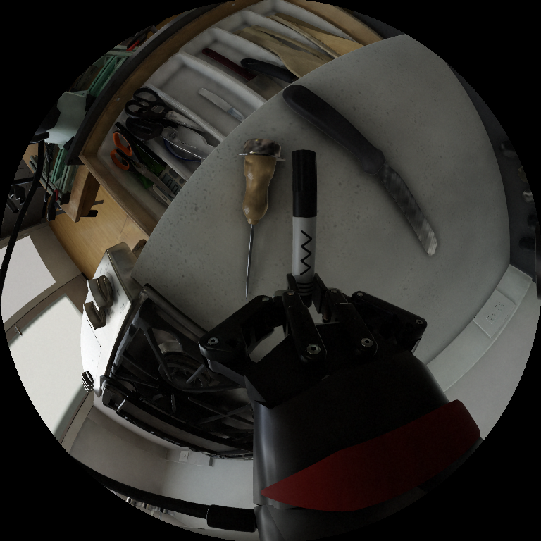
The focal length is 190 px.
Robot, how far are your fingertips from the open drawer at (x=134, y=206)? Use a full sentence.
The distance separating the open drawer at (x=134, y=206) from the fingertips is 325 millimetres.

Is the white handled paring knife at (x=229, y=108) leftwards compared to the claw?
Yes

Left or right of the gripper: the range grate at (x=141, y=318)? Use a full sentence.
With respect to the fingers, the range grate at (x=141, y=318) is located on the left.

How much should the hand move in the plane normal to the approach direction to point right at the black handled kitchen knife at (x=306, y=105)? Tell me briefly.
The gripper should go 6 millimetres right and 177 millimetres up.

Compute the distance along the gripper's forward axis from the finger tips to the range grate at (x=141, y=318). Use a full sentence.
Along where the gripper points, the separation between its tips and the range grate at (x=141, y=318) is 10 millimetres.

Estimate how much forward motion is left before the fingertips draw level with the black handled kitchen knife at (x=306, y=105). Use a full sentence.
The forward offset of the black handled kitchen knife at (x=306, y=105) from the gripper's fingertips along the tool axis is 20 millimetres.

